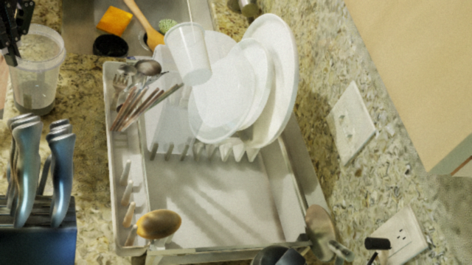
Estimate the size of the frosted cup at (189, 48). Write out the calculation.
Physical span ≈ 11.2 cm
Opposite edges: (178, 24), (206, 81)
Span in the image = sqrt((206 - 178)^2 + (81 - 24)^2) = 64 px
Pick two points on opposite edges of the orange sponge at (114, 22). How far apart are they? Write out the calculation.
Physical span ≈ 7.4 cm
Opposite edges: (103, 16), (125, 29)
Span in the image = sqrt((125 - 103)^2 + (29 - 16)^2) = 26 px
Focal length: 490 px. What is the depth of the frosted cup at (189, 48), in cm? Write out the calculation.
Depth = focal length * physical span / span in the image = 490 * 11.2 / 64 = 85.8 cm
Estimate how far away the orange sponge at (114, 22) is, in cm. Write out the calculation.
Depth = focal length * physical span / span in the image = 490 * 7.4 / 26 = 139.5 cm
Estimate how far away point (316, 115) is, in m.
1.033
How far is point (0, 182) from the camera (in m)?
0.841
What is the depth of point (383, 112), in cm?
82.7
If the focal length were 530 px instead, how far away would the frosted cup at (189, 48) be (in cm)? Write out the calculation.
Depth = focal length * physical span / span in the image = 530 * 11.2 / 64 = 92.8 cm
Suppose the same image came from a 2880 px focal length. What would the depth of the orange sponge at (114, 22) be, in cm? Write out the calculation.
Depth = focal length * physical span / span in the image = 2880 * 7.4 / 26 = 819.7 cm
